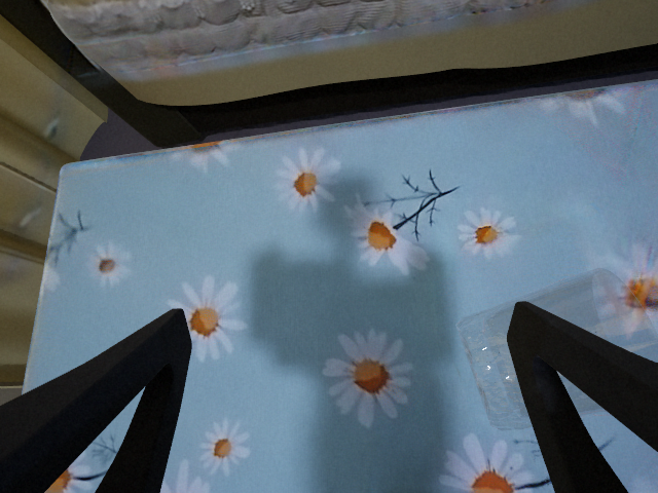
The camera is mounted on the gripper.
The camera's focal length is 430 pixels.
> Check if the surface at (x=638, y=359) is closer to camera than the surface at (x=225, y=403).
yes
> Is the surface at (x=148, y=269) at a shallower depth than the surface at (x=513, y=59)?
yes
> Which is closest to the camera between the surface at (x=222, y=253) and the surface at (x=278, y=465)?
the surface at (x=278, y=465)
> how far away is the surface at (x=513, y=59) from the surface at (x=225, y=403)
0.654 m
